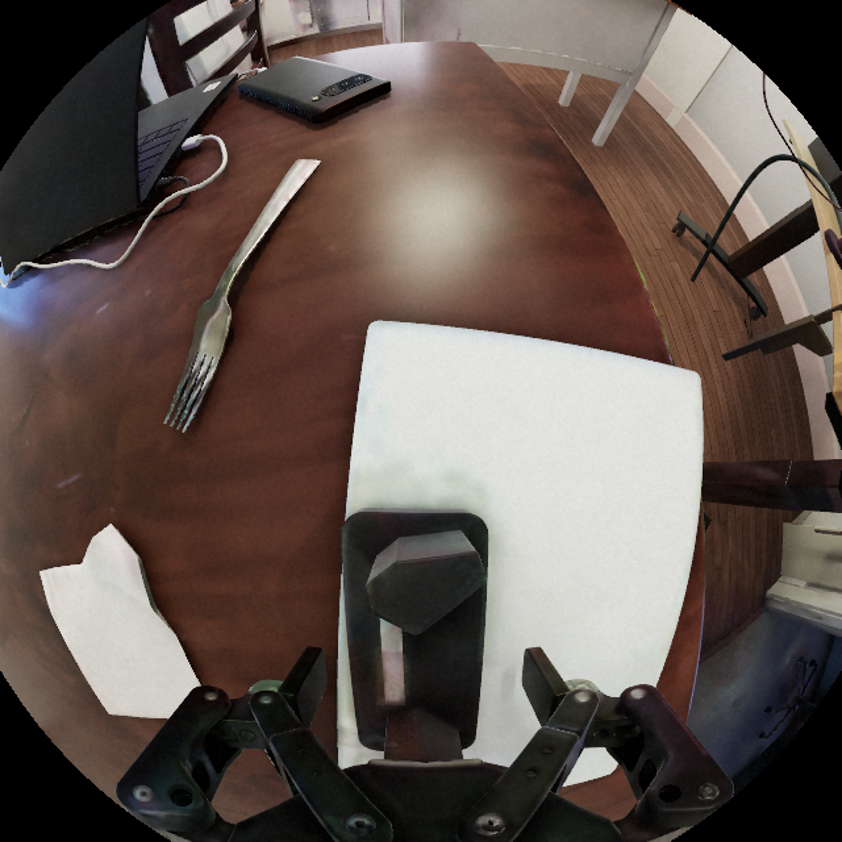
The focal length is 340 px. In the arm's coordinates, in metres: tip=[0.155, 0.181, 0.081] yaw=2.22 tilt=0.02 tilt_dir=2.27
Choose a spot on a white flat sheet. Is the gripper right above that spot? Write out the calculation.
White flat sheet: at (111, 594)
Going straight down, the gripper lands at: (422, 646)
Gap right in the image ≈ -0.207 m
Gap up in the image ≈ -0.006 m (as if seen from straight overhead; perspective puts the point's pixel above the landing spot)
Image right, in the arm's axes = (cos(yaw), sin(yaw)) = (cos(2.22), sin(2.22)) = (-0.605, 0.797)
Image up, in the arm's axes = (-sin(yaw), cos(yaw)) = (-0.797, -0.605)
Move = gap right * image right + gap up * image up = -0.207 * (-0.605, 0.797) + (-0.006) * (-0.797, -0.605) = (0.130, -0.161) m
Target = tip + move = (0.155, 0.181) + (0.130, -0.161) = (0.285, 0.020) m
Distance to move = sqrt(0.130^2 + (-0.161)^2) = 0.207 m
Lined up (within 0.02 m)? 0.207 >= 0.02, so no
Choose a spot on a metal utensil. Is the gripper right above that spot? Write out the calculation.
Metal utensil: at (213, 322)
Going straight down, the gripper lands at: (422, 646)
Gap right in the image ≈ -0.115 m
Gap up in the image ≈ 0.164 m
Image right, in the arm's axes = (cos(yaw), sin(yaw)) = (cos(2.22), sin(2.22)) = (-0.605, 0.797)
Image up, in the arm's axes = (-sin(yaw), cos(yaw)) = (-0.797, -0.605)
Move = gap right * image right + gap up * image up = -0.115 * (-0.605, 0.797) + 0.164 * (-0.797, -0.605) = (-0.061, -0.191) m
Target = tip + move = (0.155, 0.181) + (-0.061, -0.191) = (0.094, -0.010) m
Distance to move = sqrt((-0.061)^2 + (-0.191)^2) = 0.201 m
Lined up (within 0.02 m)? 0.201 >= 0.02, so no
